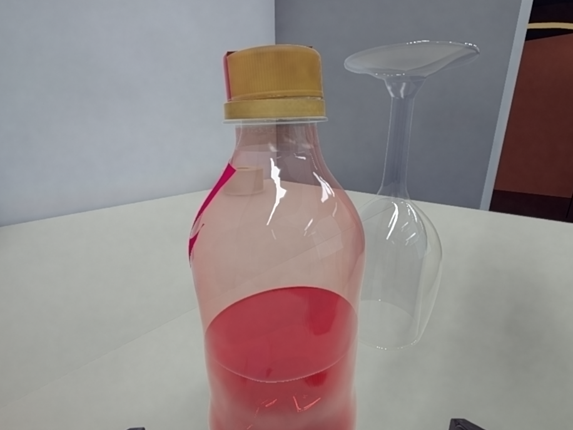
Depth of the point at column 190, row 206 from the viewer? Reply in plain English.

The camera is separated from the point at column 190, row 206 by 52.9 cm.

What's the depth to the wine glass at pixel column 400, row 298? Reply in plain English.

The scene depth at the wine glass at pixel column 400, row 298 is 16.0 cm.

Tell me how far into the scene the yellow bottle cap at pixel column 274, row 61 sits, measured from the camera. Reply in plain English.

The camera sees the yellow bottle cap at pixel column 274, row 61 at a depth of 7.0 cm.

